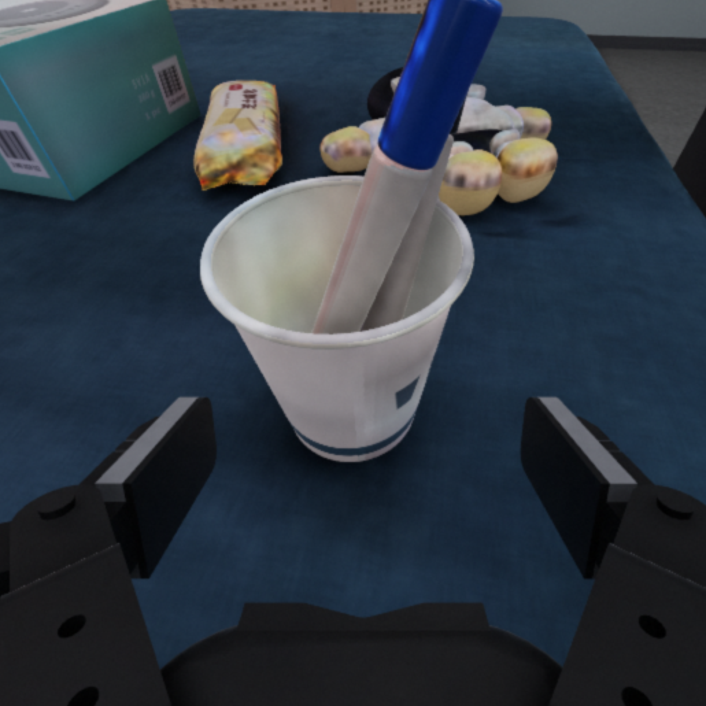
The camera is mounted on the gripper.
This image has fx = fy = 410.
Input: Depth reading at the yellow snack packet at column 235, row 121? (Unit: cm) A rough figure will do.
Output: 30 cm.
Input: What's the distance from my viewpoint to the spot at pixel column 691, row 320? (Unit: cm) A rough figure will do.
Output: 20 cm.
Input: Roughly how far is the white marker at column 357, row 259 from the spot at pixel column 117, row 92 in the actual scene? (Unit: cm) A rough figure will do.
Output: 31 cm.
